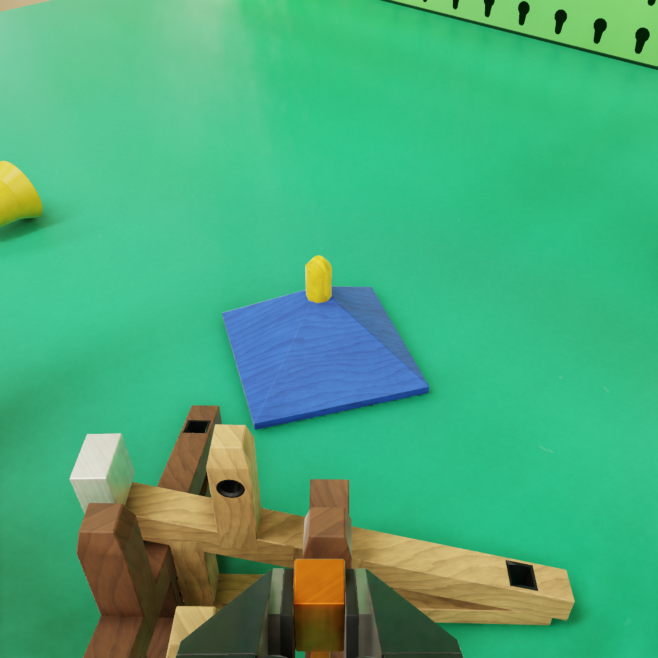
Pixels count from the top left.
range to the square pyramid at (283,354):
0.371 meters
Euclidean distance pixel (182,558) to pixel (552,560):
0.158 meters
distance between the square pyramid at (283,354) and pixel (587,261):
0.238 meters
depth reading for the brown rafter at (331,529):
0.199 meters
pixel (55,486)-the white bar at (97,473) closer to camera:
The white bar at (97,473)
